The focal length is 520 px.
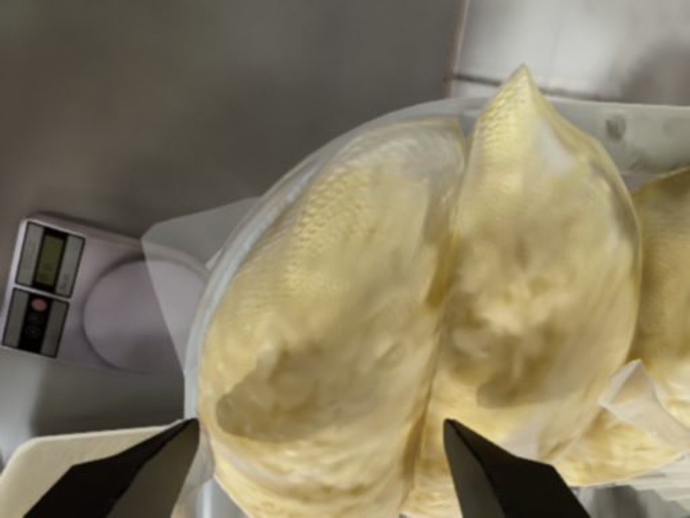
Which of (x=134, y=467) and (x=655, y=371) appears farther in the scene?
(x=655, y=371)

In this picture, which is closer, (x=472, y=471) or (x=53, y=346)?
(x=472, y=471)

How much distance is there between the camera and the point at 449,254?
135 millimetres

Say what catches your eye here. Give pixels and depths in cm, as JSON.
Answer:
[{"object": "kitchen scale", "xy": [85, 301], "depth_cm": 57.3}, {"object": "filled yellow bag", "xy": [355, 289], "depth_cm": 11.9}]

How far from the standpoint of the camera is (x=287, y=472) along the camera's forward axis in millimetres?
129

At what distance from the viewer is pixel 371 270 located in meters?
0.120

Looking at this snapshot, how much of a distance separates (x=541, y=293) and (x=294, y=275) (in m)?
0.062

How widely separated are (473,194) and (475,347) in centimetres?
3.9

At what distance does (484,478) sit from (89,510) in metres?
0.064

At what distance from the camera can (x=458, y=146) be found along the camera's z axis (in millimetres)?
135

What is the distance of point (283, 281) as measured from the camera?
12.0 centimetres

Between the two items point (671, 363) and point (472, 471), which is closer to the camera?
point (472, 471)

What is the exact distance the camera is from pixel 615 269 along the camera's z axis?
137 mm

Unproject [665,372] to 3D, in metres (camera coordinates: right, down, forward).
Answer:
(0.092, 0.033, 0.150)

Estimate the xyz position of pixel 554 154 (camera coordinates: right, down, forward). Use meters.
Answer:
(0.053, -0.026, 0.132)

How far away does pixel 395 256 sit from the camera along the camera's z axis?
0.123 m

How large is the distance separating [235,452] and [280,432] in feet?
0.059

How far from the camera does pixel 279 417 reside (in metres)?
0.122
